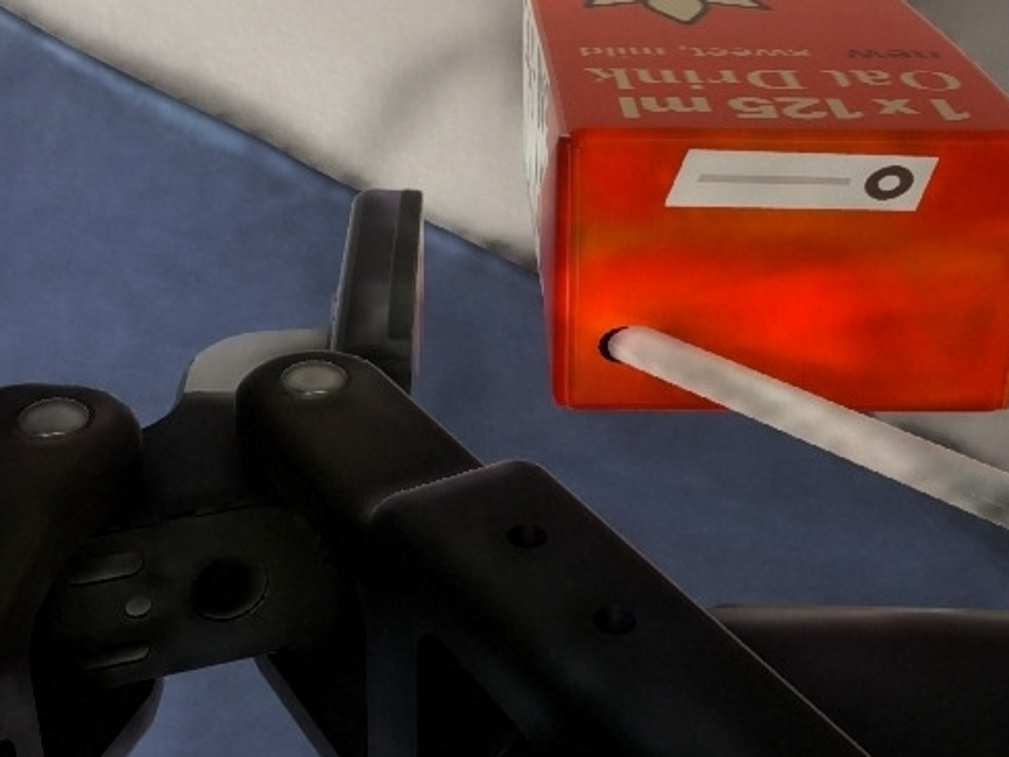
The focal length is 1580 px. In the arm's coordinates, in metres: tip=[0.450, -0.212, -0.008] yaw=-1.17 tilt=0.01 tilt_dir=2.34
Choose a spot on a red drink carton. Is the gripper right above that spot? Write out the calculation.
Red drink carton: at (654, 65)
Spot straight below the gripper: (677, 39)
Offset right in the picture ≈ -0.011 m
Offset up in the picture ≈ 0.019 m
Picture right, in the arm's axes = (cos(yaw), sin(yaw)) = (cos(-1.17), sin(-1.17)) = (0.390, -0.921)
Picture up, in the arm's axes = (-sin(yaw), cos(yaw)) = (0.921, 0.390)
Move = offset right * picture right + offset up * picture up = -0.011 * (0.390, -0.921) + 0.019 * (0.921, 0.390) = (0.013, 0.018) m
Goal = tip + move = (0.450, -0.212) + (0.013, 0.018) = (0.463, -0.194) m
Length of the move = sqrt(0.013^2 + 0.018^2) = 0.022 m
Lined up (within 0.02 m)? 0.022 >= 0.02, so no
